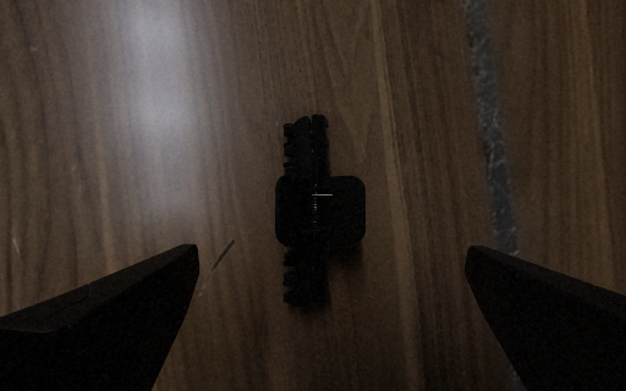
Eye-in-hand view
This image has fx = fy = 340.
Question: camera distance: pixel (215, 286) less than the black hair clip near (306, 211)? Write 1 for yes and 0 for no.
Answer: 0

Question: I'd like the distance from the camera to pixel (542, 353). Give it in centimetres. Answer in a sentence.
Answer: In this image, the depth of pixel (542, 353) is roughly 7.8 cm.

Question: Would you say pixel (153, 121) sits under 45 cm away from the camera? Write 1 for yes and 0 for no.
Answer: 1

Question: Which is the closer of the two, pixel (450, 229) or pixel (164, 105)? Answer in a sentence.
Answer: Comparing pixel (450, 229) and pixel (164, 105), the smaller distance from the camera belongs to pixel (164, 105).

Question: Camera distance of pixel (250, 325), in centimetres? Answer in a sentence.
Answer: From the lens, pixel (250, 325) is about 20.9 cm away.

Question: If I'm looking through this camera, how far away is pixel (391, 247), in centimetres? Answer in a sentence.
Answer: Along the camera's viewing axis, pixel (391, 247) is 22.9 cm out.

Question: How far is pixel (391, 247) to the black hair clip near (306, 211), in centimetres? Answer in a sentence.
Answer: The segment joining pixel (391, 247) and the black hair clip near (306, 211) has a length of 8.0 cm.

